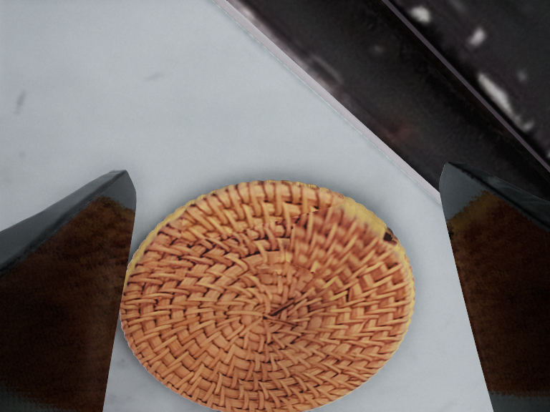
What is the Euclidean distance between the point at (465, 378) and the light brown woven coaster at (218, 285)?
11 centimetres
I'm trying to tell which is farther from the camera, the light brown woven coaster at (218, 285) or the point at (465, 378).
The point at (465, 378)
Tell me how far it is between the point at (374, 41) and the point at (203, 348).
12 centimetres
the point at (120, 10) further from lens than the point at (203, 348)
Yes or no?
No
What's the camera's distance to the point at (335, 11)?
17 centimetres
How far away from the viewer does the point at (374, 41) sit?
17 centimetres
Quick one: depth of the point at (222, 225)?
17 centimetres
